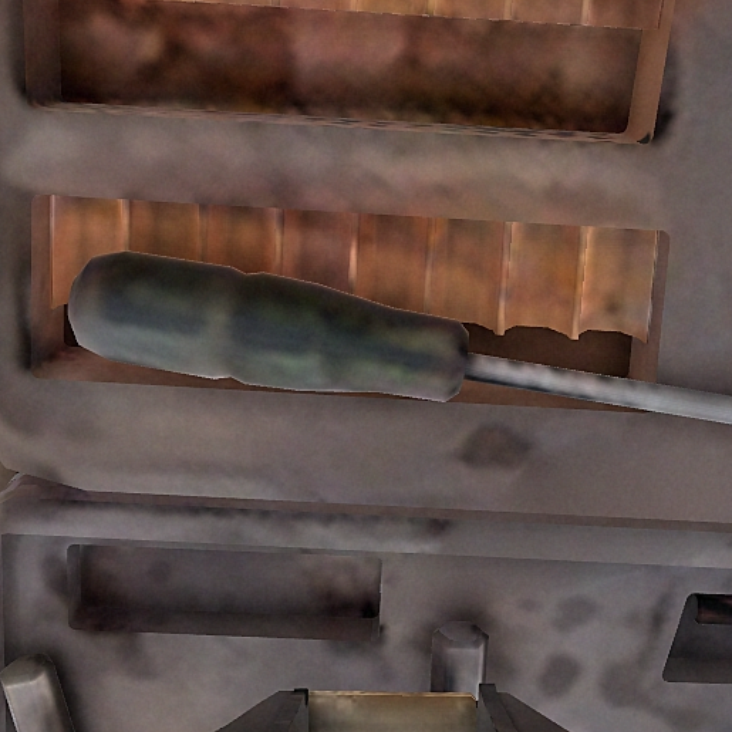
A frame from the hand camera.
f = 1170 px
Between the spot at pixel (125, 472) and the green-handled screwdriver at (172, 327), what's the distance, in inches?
Just about 1.4 inches.
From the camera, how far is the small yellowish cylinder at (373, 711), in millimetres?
185 millimetres.
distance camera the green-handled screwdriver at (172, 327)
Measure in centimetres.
Estimated at 19.7 centimetres.
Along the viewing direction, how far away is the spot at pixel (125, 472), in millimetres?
217 millimetres from the camera.
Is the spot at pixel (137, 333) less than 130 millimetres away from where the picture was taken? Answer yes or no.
no
